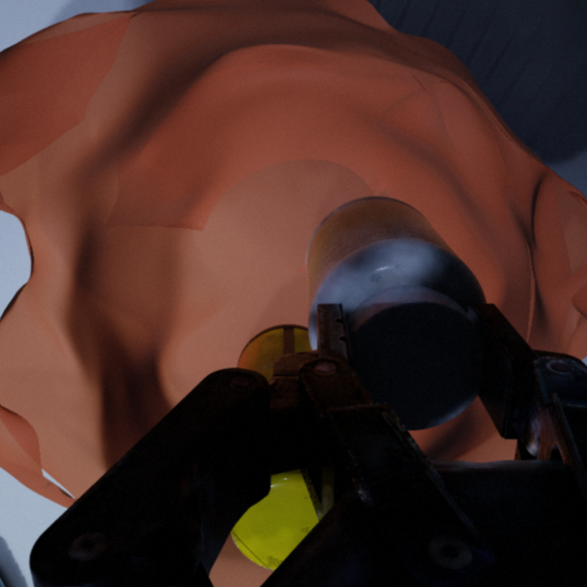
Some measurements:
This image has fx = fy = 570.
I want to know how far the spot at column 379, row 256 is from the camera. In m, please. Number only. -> 0.166
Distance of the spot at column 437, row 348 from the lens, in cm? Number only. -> 15.2
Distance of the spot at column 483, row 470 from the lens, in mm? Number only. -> 96
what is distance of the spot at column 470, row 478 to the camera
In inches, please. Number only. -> 3.7
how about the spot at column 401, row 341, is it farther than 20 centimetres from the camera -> no
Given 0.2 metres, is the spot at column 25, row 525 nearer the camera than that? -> no
